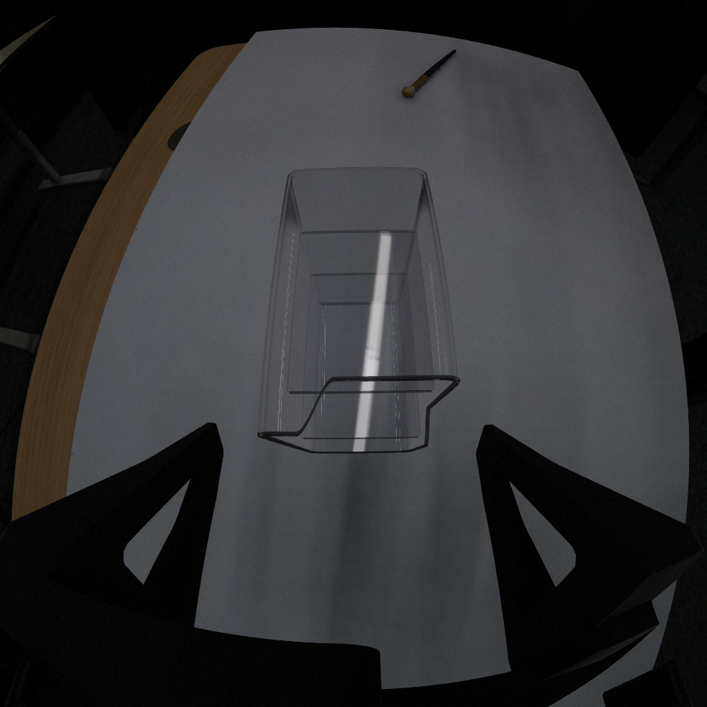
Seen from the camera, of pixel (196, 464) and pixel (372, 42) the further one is pixel (372, 42).
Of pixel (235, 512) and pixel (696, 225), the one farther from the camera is pixel (696, 225).
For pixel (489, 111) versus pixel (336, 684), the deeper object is pixel (489, 111).
